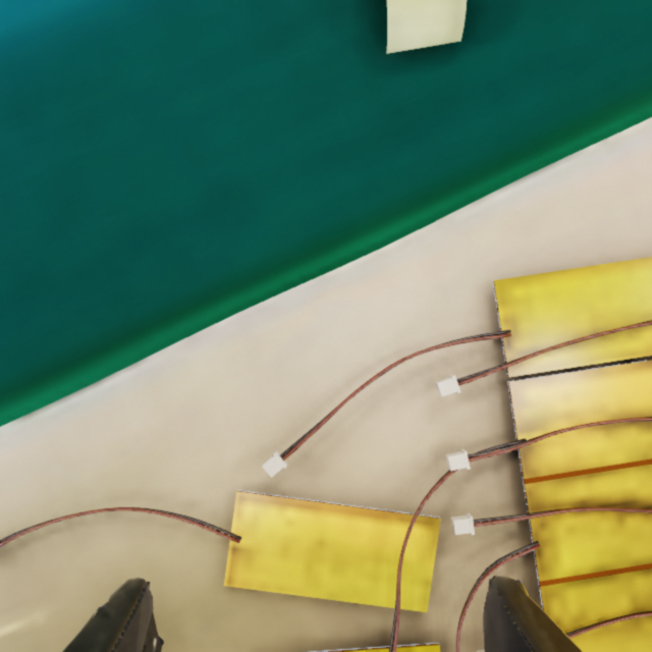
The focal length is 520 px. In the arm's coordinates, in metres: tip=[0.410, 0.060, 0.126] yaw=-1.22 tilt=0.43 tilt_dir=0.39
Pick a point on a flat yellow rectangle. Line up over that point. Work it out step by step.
Flat yellow rectangle: pixel (314, 532)
Spot straight below the gripper: (320, 539)
Error right in the picture ≈ -0.002 m
Error up in the picture ≈ 0.002 m
Picture right, in the arm's axes = (cos(yaw), sin(yaw)) = (cos(-1.22), sin(-1.22)) = (0.344, -0.939)
Picture up, in the arm's axes = (-sin(yaw), cos(yaw)) = (0.939, 0.344)
Move = error right × picture right + error up × picture up = -0.002 × (0.344, -0.939) + 0.002 × (0.939, 0.344) = (0.001, 0.003) m
Goal = tip + move = (0.410, 0.060) + (0.001, 0.003) = (0.411, 0.063) m
Length of the move = √(0.001² + 0.003²) = 0.003 m
Lined up already (within 0.02 m)? 0.003 < 0.02, so yes
